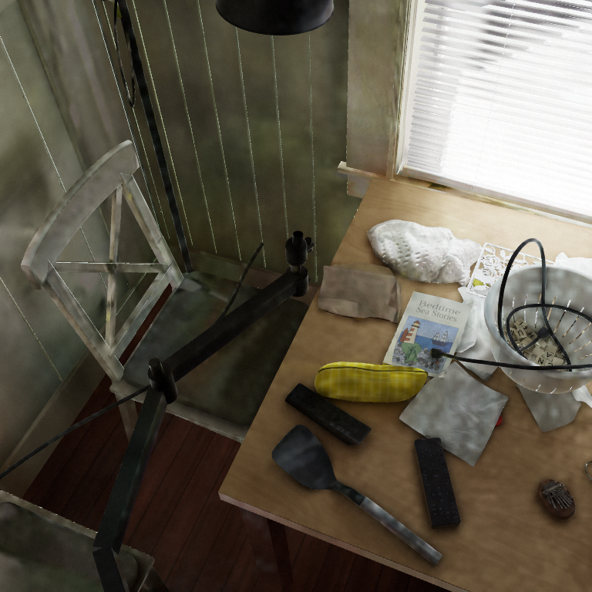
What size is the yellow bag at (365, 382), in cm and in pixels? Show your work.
Physical size ≈ 20.6 cm
Opposite edges: (315, 378), (422, 387)
Apparent size = sqrt((422 - 315)^2 + (387 - 378)^2) = 107 px
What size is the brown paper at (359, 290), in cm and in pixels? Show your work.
Physical size ≈ 17.7 cm
Opposite edges: (321, 284), (400, 297)
Apparent size = sqrt((400 - 321)^2 + (297 - 284)^2) = 80 px
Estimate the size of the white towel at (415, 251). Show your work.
Physical size ≈ 23.7 cm
Opposite edges: (370, 243), (474, 262)
Apparent size = sqrt((474 - 370)^2 + (262 - 243)^2) = 106 px
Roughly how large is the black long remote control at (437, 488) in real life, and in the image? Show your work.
Physical size ≈ 16.3 cm
Opposite edges: (427, 438), (446, 527)
Apparent size = sqrt((446 - 427)^2 + (527 - 438)^2) = 91 px
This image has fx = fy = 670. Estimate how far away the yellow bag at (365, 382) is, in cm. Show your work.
Depth = focal length * physical size / apparent size = 670 * 20.6 / 107 = 129.0 cm
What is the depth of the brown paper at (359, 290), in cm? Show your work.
Depth = focal length * physical size / apparent size = 670 * 17.7 / 80 = 148.2 cm
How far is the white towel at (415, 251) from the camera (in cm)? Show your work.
Depth = focal length * physical size / apparent size = 670 * 23.7 / 106 = 149.8 cm
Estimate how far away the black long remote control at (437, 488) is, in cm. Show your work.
Depth = focal length * physical size / apparent size = 670 * 16.3 / 91 = 120.0 cm
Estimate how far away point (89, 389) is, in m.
2.18
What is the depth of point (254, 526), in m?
1.35
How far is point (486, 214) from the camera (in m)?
1.62
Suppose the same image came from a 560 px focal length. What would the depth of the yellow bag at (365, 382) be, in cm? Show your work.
Depth = focal length * physical size / apparent size = 560 * 20.6 / 107 = 107.8 cm
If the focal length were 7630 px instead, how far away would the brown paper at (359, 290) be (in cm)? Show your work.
Depth = focal length * physical size / apparent size = 7630 * 17.7 / 80 = 1688.1 cm
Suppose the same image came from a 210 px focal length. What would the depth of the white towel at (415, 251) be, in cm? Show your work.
Depth = focal length * physical size / apparent size = 210 * 23.7 / 106 = 47.0 cm
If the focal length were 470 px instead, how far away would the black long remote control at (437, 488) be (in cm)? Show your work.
Depth = focal length * physical size / apparent size = 470 * 16.3 / 91 = 84.2 cm
